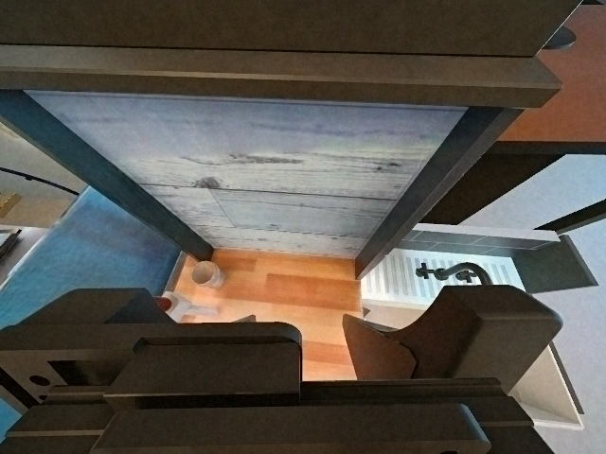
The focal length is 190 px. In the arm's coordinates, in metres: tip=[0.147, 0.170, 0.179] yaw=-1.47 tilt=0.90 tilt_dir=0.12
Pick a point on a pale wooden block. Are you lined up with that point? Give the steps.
Pale wooden block: pixel (180, 300)
Going straight down, the gripper lands at: (303, 321)
Offset right in the image ≈ -0.164 m
Offset up in the image ≈ 0.027 m
Image right, in the arm's axes = (cos(yaw), sin(yaw)) = (cos(-1.47), sin(-1.47)) = (0.101, -0.995)
Image up, in the arm's axes = (-sin(yaw), cos(yaw)) = (0.995, 0.101)
Move = offset right * image right + offset up * image up = -0.164 * (0.101, -0.995) + 0.027 * (0.995, 0.101) = (0.010, 0.166) m
Goal = tip + move = (0.147, 0.170) + (0.010, 0.166) = (0.157, 0.336) m
Length of the move = sqrt(0.010^2 + 0.166^2) = 0.166 m
Lined up (within 0.02 m)? 0.166 >= 0.02, so no
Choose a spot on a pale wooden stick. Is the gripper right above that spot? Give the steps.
Pale wooden stick: pixel (211, 312)
Going straight down, the gripper lands at: (303, 321)
Offset right in the image ≈ -0.171 m
Offset up in the image ≈ 0.017 m
Image right, in the arm's axes = (cos(yaw), sin(yaw)) = (cos(-1.47), sin(-1.47)) = (0.101, -0.995)
Image up, in the arm's axes = (-sin(yaw), cos(yaw)) = (0.995, 0.101)
Move = offset right * image right + offset up * image up = -0.171 * (0.101, -0.995) + 0.017 * (0.995, 0.101) = (0.000, 0.172) m
Goal = tip + move = (0.147, 0.170) + (0.000, 0.172) = (0.147, 0.342) m
Length of the move = sqrt(0.000^2 + 0.172^2) = 0.172 m
Lined up (within 0.02 m)? 0.172 >= 0.02, so no
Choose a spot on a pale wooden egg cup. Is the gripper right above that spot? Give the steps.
Pale wooden egg cup: pixel (200, 278)
Going straight down, the gripper lands at: (303, 321)
Offset right in the image ≈ -0.205 m
Offset up in the image ≈ 0.080 m
Image right, in the arm's axes = (cos(yaw), sin(yaw)) = (cos(-1.47), sin(-1.47)) = (0.101, -0.995)
Image up, in the arm's axes = (-sin(yaw), cos(yaw)) = (0.995, 0.101)
Move = offset right * image right + offset up * image up = -0.205 * (0.101, -0.995) + 0.080 * (0.995, 0.101) = (0.059, 0.212) m
Goal = tip + move = (0.147, 0.170) + (0.059, 0.212) = (0.206, 0.382) m
Length of the move = sqrt(0.059^2 + 0.212^2) = 0.220 m
Lined up (within 0.02 m)? 0.220 >= 0.02, so no
